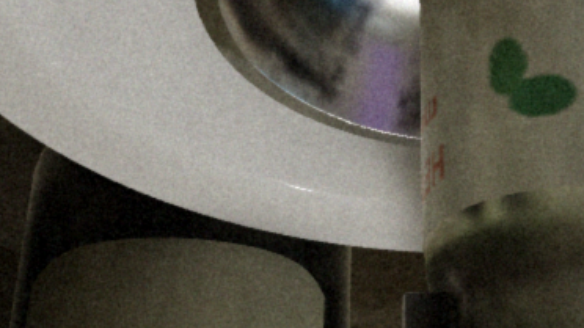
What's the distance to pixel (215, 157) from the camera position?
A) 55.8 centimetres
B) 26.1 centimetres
B
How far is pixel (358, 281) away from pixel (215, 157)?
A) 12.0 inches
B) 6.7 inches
B
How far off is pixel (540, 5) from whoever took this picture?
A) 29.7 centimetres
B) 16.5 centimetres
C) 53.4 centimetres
B
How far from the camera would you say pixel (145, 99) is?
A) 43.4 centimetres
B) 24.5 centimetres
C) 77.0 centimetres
B
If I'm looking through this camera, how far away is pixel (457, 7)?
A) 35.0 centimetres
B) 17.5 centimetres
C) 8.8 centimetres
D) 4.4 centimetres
B
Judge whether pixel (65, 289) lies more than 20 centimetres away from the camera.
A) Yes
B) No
A
